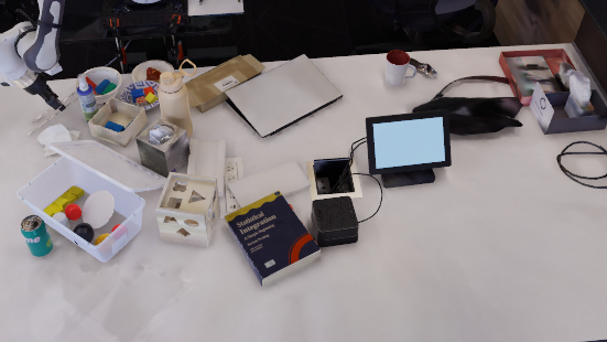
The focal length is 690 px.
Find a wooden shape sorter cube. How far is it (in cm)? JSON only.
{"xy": [182, 217], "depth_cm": 187.1}
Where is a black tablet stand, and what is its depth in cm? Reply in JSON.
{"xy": [426, 142], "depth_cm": 209.3}
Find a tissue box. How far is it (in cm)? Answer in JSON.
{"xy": [159, 147], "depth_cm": 204.1}
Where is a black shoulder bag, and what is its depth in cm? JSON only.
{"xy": [500, 114], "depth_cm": 229.9}
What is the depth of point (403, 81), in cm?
244.5
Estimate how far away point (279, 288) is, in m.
1.862
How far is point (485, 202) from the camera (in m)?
2.087
